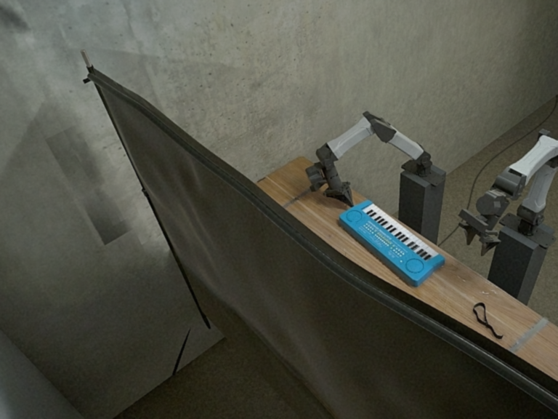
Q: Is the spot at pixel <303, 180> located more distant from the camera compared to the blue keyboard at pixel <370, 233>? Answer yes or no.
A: yes
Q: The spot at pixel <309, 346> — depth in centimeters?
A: approximately 130 cm
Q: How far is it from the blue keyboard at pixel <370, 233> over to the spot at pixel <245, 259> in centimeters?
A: approximately 77 cm
